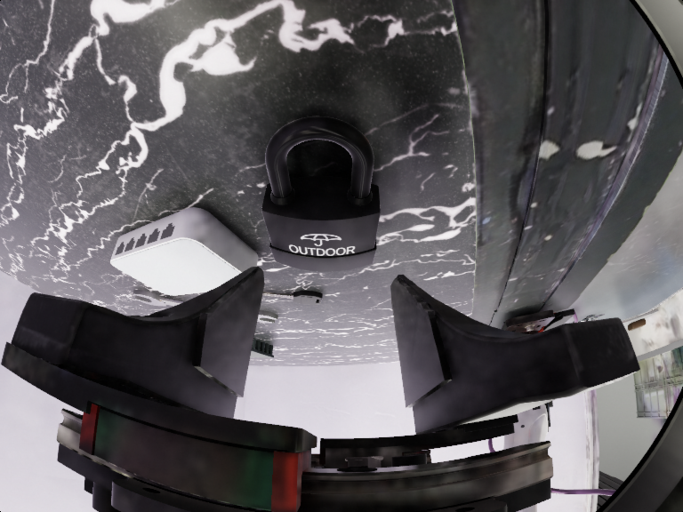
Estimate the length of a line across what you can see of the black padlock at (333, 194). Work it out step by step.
True size ≈ 5.2 cm
Endpoints: (265, 194), (379, 194)
Size in the image = 379 - 265 = 114 px
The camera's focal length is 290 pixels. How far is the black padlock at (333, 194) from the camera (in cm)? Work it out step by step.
Distance = focal length × true size / size in the image = 290 × 5.2 / 114 = 13.2 cm
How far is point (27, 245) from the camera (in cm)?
19.5
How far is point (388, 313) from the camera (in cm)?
32.7
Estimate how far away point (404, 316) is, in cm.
12.6
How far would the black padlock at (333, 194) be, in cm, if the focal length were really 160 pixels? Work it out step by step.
Distance = focal length × true size / size in the image = 160 × 5.2 / 114 = 7.3 cm
